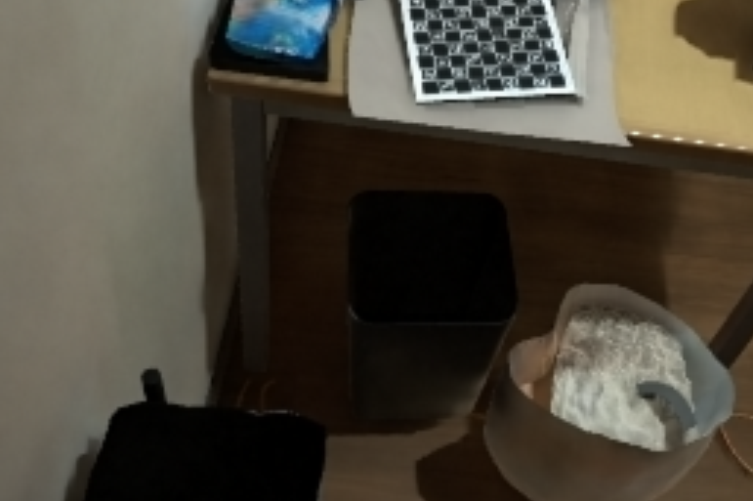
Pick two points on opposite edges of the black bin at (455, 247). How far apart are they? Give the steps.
Real size ≈ 41.3 cm
Edge pixels: (433, 190), (433, 418)
Size in the image = 418 − 190 = 228 px
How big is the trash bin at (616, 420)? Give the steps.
Real size ≈ 38.5 cm
Edge pixels: (518, 490), (685, 323)
Size in the image = √((685 − 518)² + (490 − 323)²) = 236 px
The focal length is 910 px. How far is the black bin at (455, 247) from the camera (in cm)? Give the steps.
Distance = focal length × real size ÷ size in the image = 910 × 41.3 ÷ 228 = 164.8 cm
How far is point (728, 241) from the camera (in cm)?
202.8
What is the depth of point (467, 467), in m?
1.584
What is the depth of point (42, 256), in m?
0.706
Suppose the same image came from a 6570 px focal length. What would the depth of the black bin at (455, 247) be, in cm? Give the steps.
Distance = focal length × real size ÷ size in the image = 6570 × 41.3 ÷ 228 = 1190.1 cm
